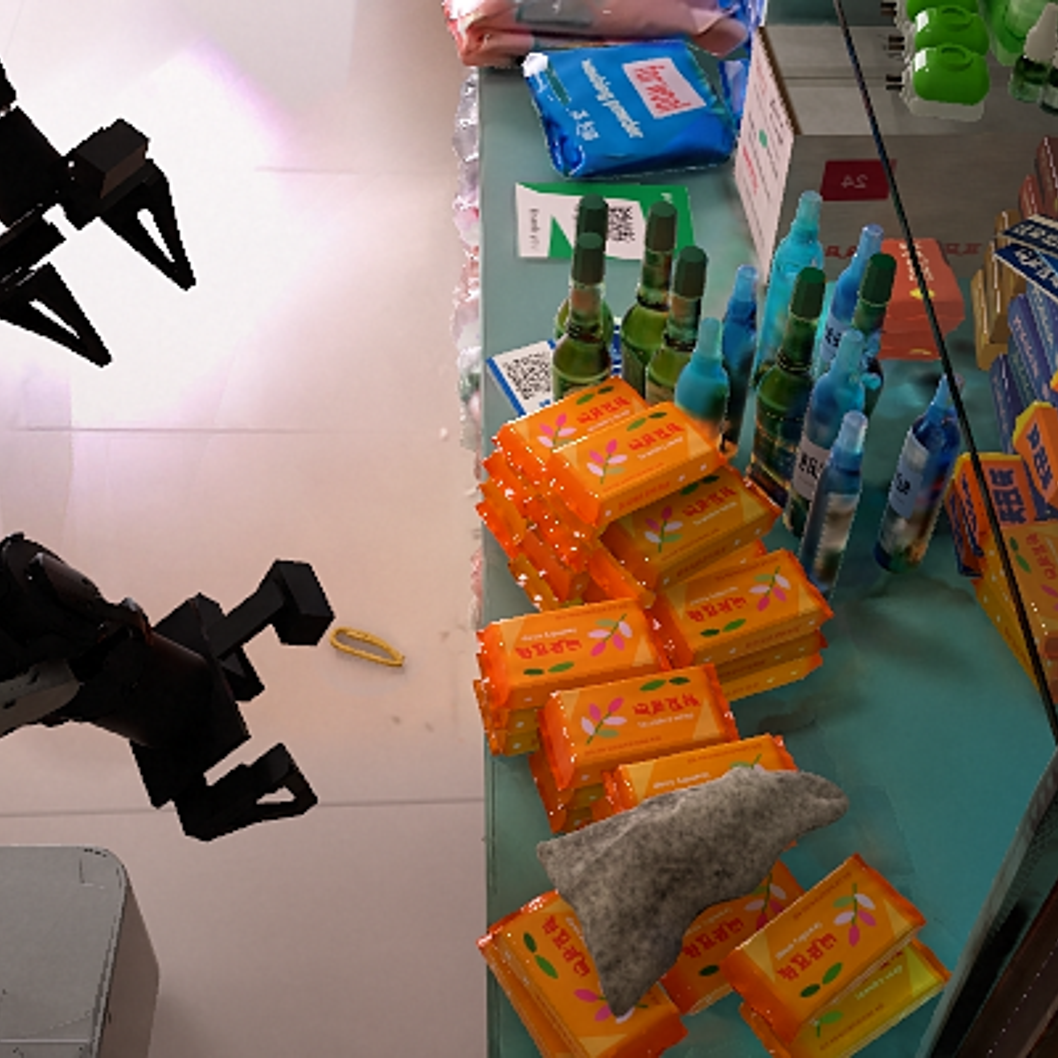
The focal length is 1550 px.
| width of the blue detergent bag at 609,109 in scene | 20.1 cm. |
| the orange soap package at 580,733 measured length | 13.0 cm. |
| the orange soap package at 580,733 observed depth | 104.3 cm. |
| lens-to-grey cloth distance | 98.0 cm. |
